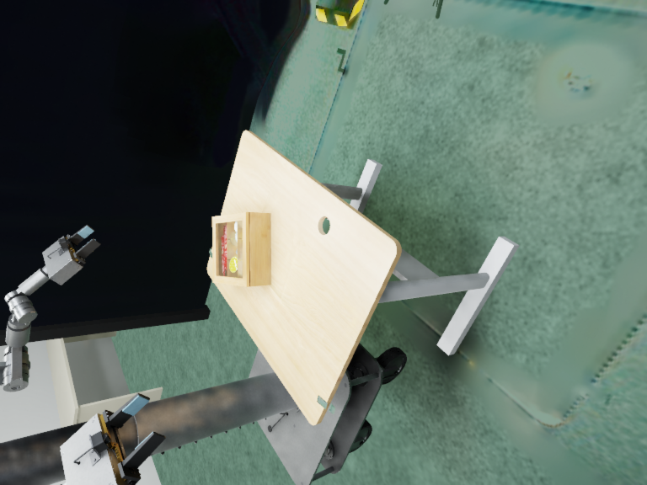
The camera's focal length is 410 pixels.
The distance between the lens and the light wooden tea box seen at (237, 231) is 1.30 metres.
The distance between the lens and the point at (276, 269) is 1.29 metres.
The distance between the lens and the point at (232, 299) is 1.50 metres.
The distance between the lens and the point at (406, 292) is 1.13 metres.
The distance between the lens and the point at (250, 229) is 1.26 metres.
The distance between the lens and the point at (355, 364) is 1.59 metres.
